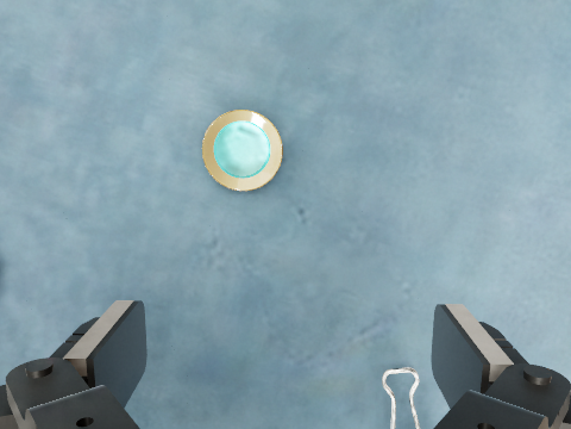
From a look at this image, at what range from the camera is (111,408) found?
0.267 feet

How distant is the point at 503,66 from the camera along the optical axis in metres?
0.19

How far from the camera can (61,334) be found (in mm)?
218

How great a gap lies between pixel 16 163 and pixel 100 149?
0.03m

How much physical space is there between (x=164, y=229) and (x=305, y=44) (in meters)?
0.09

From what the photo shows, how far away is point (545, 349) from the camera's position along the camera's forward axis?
0.21m

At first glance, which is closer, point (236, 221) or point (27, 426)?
point (27, 426)

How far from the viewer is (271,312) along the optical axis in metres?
0.21

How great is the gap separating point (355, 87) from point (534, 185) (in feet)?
0.26

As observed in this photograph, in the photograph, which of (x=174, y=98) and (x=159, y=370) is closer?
(x=174, y=98)

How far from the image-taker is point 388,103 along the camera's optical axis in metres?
0.19

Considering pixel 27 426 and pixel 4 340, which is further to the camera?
pixel 4 340

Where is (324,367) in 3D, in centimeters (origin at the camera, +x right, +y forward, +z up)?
(1.6, 21.8, -6.5)

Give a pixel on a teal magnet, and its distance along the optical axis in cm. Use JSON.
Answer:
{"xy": [240, 150], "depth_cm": 18.6}

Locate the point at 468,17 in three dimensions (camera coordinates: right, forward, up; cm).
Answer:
(6.6, 18.6, 7.1)

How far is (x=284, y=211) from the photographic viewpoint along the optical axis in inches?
8.02

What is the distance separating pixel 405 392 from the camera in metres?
0.22

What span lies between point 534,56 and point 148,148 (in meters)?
0.15
